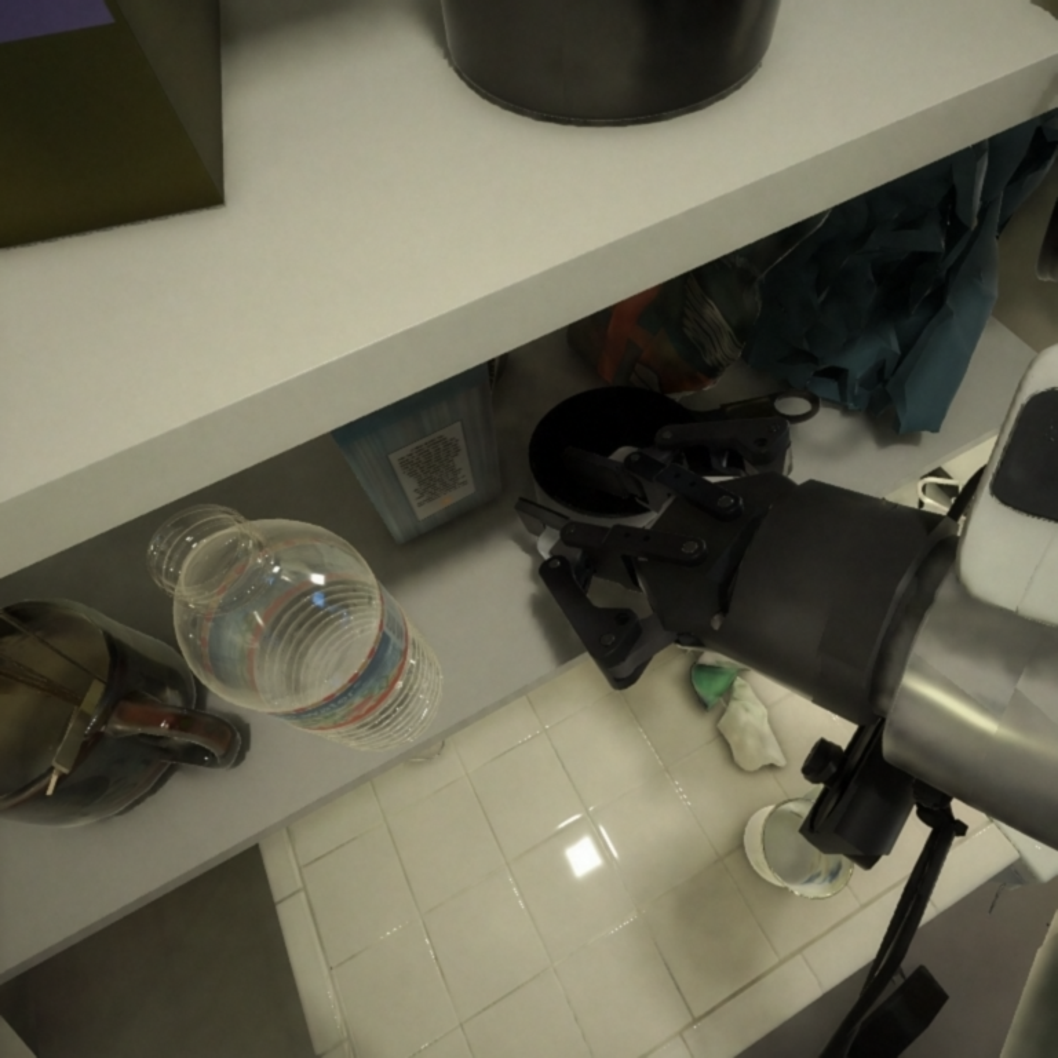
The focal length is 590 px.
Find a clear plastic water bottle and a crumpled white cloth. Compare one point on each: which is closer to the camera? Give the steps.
Clear plastic water bottle: at (285, 586), depth: about 16.6 cm
Crumpled white cloth: at (761, 745), depth: about 71.9 cm
Depths: 16.6 < 71.9
Closer to the camera: clear plastic water bottle
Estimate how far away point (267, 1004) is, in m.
1.397
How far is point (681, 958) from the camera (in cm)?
65.2
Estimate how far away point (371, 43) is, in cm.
17.2
